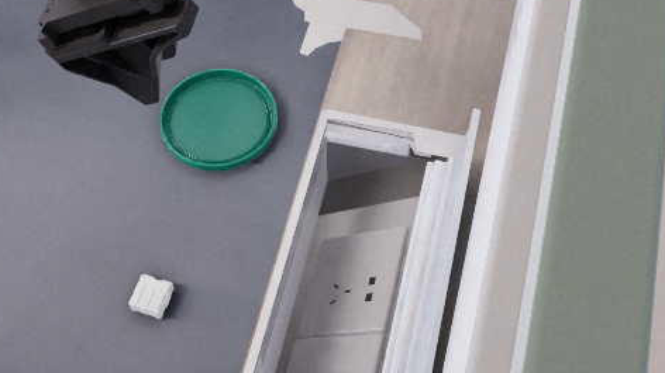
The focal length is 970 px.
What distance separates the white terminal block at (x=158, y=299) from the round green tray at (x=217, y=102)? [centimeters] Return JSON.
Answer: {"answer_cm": 17.4}
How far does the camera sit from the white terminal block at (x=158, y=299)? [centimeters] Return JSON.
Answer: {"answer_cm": 66.5}
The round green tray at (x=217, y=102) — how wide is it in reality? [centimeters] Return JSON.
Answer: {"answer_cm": 9.2}
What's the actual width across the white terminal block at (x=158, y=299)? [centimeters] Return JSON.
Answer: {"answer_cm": 2.5}
